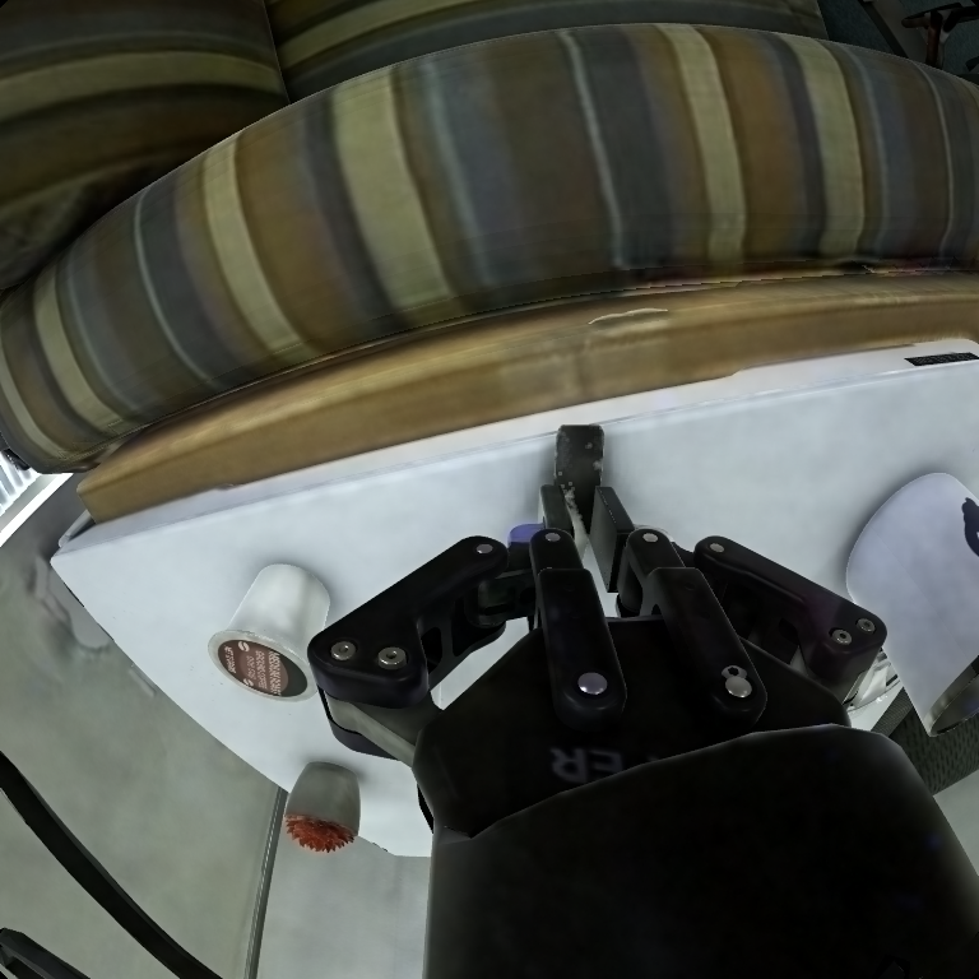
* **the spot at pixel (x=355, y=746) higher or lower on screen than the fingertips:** Lower.
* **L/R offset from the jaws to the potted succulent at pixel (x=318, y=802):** Left by 16.0 centimetres.
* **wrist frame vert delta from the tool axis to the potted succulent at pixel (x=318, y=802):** Down by 25.5 centimetres.
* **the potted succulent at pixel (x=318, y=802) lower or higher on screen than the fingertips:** Lower.
